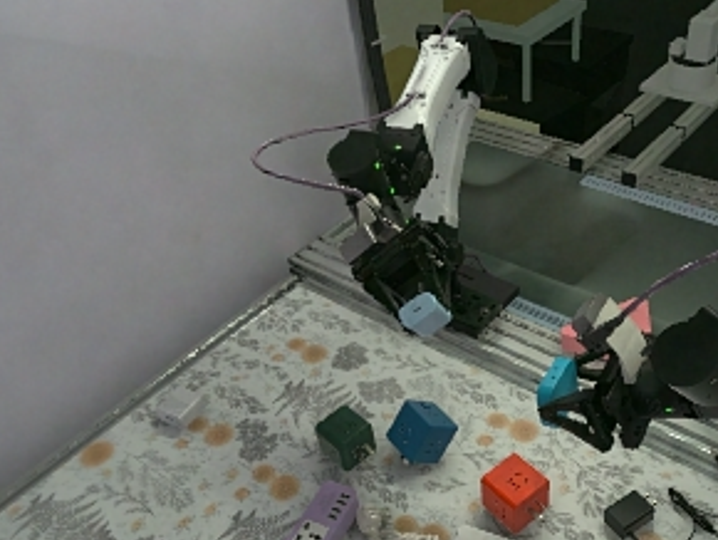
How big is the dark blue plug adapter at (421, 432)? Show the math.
True size ≈ 8.8 cm
Endpoints: (404, 462), (436, 406)
Size in the image = √((436 − 404)² + (462 − 406)²) = 64 px
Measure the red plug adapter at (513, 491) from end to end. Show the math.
True size ≈ 7.6 cm
Endpoints: (490, 470), (539, 514)
Size in the image = √((539 − 490)² + (514 − 470)²) = 66 px
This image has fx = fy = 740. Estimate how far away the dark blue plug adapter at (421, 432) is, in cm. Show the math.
Depth = focal length × true size / size in the image = 740 × 8.8 / 64 = 101.8 cm
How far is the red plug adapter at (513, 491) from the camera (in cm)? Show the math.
Depth = focal length × true size / size in the image = 740 × 7.6 / 66 = 85.2 cm
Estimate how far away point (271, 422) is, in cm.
106.2
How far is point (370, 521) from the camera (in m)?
0.891
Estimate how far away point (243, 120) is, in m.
1.161
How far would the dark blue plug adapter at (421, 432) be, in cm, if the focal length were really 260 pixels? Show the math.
Depth = focal length × true size / size in the image = 260 × 8.8 / 64 = 35.8 cm
